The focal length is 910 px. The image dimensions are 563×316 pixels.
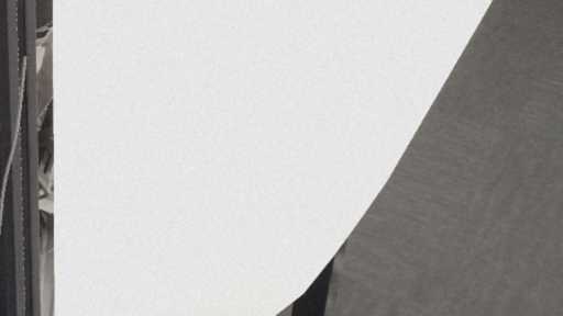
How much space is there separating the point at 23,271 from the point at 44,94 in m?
0.11

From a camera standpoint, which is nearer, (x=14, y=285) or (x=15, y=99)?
(x=15, y=99)

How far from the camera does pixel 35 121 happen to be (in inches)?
18.01

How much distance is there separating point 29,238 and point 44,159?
0.207 feet

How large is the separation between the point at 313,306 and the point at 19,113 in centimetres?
92.5

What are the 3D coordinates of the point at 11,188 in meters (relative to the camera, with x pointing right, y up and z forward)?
(-0.136, -0.015, 0.458)

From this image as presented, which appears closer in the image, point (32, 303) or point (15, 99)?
point (15, 99)

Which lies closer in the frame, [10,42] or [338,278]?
[10,42]

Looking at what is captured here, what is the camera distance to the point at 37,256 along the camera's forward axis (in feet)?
1.63

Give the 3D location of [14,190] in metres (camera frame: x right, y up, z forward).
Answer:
(-0.135, -0.016, 0.459)

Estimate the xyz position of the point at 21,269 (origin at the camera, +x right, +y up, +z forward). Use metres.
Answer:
(-0.139, -0.060, 0.486)

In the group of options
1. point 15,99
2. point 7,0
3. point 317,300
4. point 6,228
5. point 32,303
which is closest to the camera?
point 7,0

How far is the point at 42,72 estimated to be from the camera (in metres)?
0.54

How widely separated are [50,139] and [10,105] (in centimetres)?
10.7

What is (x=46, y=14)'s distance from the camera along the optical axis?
50.08 inches

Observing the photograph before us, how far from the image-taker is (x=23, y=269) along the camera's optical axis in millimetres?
487

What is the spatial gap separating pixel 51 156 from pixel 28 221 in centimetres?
7.0

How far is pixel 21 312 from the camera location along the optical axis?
498mm

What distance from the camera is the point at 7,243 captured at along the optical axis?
1.560 feet

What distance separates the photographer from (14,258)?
47.8 cm

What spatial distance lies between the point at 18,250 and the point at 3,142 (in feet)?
0.21

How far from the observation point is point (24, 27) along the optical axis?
1.409 ft

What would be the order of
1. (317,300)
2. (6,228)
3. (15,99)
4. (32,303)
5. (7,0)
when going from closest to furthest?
(7,0)
(15,99)
(6,228)
(32,303)
(317,300)
